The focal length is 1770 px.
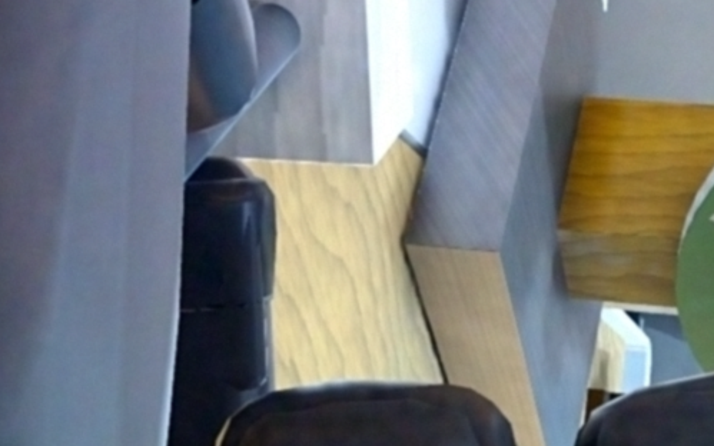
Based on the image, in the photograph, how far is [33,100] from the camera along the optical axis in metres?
0.061

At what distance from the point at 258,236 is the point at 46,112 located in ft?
0.296

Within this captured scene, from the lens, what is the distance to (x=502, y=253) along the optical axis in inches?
11.20

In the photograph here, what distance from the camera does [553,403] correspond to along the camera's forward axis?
1.106ft

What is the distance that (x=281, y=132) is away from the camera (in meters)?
0.181

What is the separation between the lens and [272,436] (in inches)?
3.70

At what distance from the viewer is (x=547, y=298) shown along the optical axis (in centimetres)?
32.3

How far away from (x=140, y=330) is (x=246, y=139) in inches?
4.13

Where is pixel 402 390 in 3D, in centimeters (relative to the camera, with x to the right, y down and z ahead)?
(0.2, 0.9, 9.6)

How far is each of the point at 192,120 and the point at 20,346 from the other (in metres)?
0.090

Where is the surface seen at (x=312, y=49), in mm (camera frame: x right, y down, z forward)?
(-4, -17, 177)

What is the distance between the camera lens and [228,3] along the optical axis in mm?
135

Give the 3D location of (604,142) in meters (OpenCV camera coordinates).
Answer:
(0.047, -0.016, 0.336)

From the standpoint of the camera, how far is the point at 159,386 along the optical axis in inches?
3.19

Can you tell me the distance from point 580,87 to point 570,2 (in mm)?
22

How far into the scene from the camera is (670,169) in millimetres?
329
